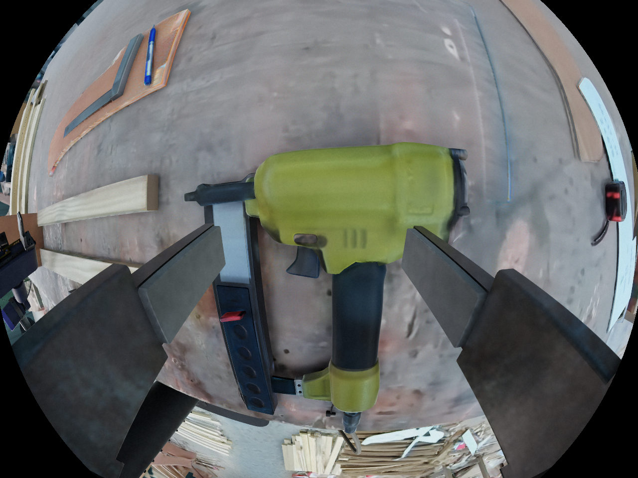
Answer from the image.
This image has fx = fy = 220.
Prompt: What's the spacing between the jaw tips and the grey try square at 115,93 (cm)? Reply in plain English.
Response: Measured from the fingertips, the grey try square at 115,93 is 41.1 cm away.

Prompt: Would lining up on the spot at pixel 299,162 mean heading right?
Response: no

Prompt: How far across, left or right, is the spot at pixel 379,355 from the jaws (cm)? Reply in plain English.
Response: Lining my fingers up with the spot at pixel 379,355 takes a sideways move of 7.1 cm right.

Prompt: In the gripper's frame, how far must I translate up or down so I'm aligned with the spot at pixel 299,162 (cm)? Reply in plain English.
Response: The gripper's vertical error to the spot at pixel 299,162, expressed in its own frame, is 3.1 cm up.

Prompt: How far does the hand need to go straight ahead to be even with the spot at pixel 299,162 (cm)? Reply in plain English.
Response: The fingertips would draw level with the spot at pixel 299,162 after a forward move of 7.9 cm.

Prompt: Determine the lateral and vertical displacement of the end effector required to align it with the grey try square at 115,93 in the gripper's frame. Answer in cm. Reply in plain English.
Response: The in-plane displacement from the gripper axis to the grey try square at 115,93 amounts to 31.7 cm left and 18.1 cm up.

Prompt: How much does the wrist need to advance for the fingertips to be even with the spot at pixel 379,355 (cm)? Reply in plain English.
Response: The approach-axis offset between the TCP and the spot at pixel 379,355 is 8.0 cm.

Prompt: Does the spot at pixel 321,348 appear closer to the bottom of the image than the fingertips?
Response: Yes.

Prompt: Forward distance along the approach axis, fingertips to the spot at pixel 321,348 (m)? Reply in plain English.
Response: The approach-axis offset between the TCP and the spot at pixel 321,348 is 0.090 m.

